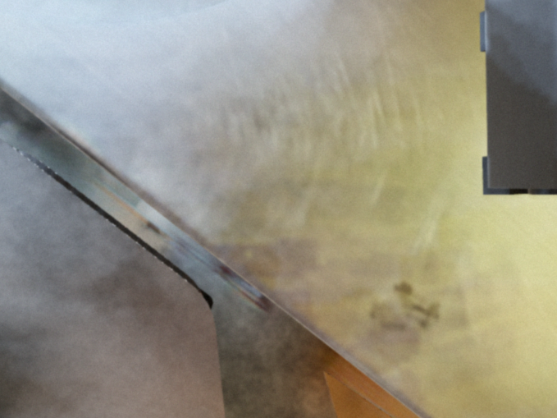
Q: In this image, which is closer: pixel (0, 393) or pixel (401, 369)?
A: Pixel (401, 369)
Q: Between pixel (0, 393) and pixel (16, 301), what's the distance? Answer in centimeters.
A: 9.7 cm
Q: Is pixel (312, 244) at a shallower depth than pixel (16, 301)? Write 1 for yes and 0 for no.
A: 1
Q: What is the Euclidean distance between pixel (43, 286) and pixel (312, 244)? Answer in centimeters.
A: 47.0 cm
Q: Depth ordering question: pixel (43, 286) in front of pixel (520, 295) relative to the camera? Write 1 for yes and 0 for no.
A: 0
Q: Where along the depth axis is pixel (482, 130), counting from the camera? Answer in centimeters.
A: 20.4 cm
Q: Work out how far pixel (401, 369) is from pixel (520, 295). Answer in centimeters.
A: 5.8 cm
